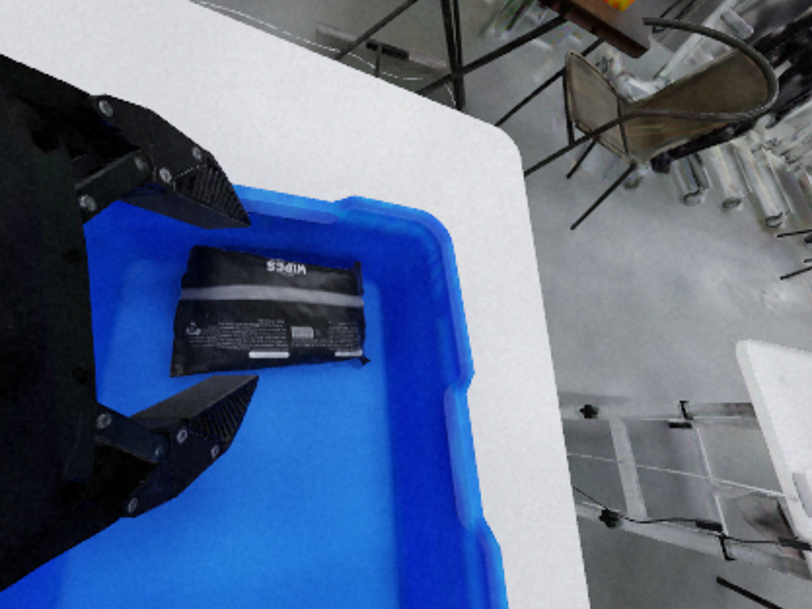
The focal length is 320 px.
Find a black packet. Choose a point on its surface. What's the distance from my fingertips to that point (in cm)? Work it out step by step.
Where the fingertips would meet: pixel (243, 301), depth ≈ 18.9 cm
Black packet: pixel (263, 322), depth ≈ 20.1 cm
Ahead = object depth − fingertip depth = 20.1 − 18.9 = 1.2 cm
Right of the fingertips ≈ 0.7 cm
Down from the fingertips ≈ 1.3 cm
Distance = √(ahead² + right² + down²) = √(1.2² + 0.7² + 1.3²) = 1.9 cm
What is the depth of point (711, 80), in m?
1.217
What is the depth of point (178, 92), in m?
0.270
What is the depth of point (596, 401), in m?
1.391
